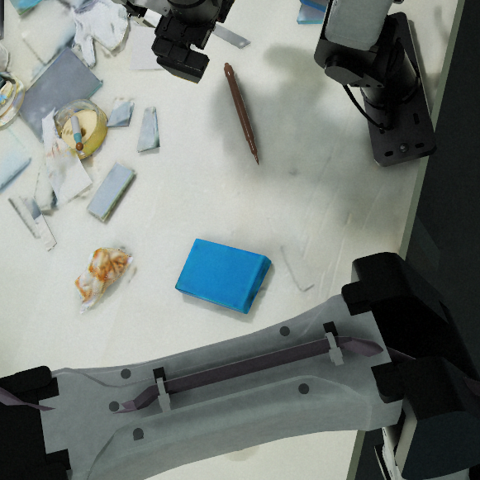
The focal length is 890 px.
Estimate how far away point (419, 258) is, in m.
1.667
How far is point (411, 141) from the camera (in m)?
1.002
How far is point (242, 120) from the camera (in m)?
1.130
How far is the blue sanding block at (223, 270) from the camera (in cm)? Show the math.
Real size ≈ 6.9 cm
Endpoints: (213, 303), (232, 247)
Size in the image = √((232 − 213)² + (303 − 247)²) = 59 px
Depth = focal length × real size / size in the image = 890 × 6.9 / 59 = 104.1 cm
